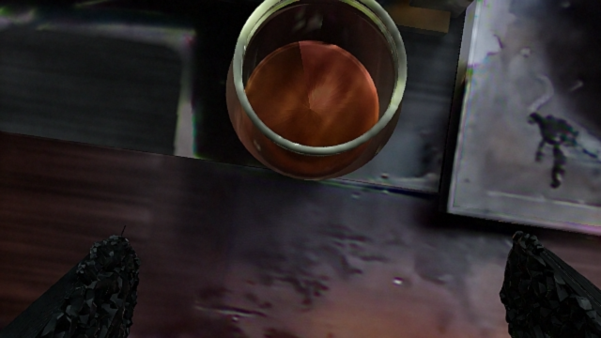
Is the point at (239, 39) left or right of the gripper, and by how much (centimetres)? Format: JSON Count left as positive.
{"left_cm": 2.3}
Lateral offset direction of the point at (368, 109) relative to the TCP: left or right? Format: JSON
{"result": "right"}
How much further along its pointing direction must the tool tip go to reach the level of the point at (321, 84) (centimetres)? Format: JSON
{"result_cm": 13.9}
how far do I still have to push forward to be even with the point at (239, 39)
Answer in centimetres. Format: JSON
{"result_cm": 6.3}
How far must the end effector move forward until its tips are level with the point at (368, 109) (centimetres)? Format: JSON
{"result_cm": 13.1}
